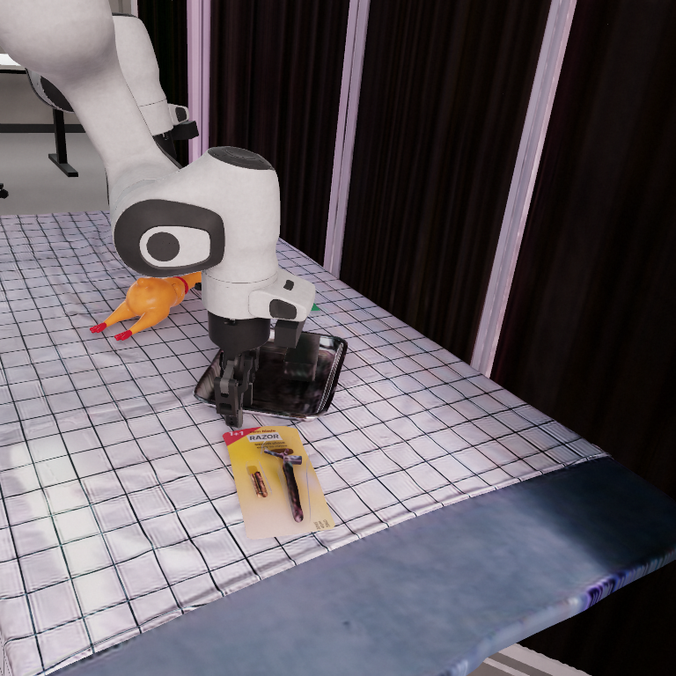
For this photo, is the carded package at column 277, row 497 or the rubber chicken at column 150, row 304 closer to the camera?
The carded package.

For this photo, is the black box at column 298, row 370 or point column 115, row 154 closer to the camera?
Point column 115, row 154.

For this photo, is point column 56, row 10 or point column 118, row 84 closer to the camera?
Point column 56, row 10.

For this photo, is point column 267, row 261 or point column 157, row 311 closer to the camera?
Point column 267, row 261.

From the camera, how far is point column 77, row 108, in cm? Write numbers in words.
Sixty-eight centimetres.

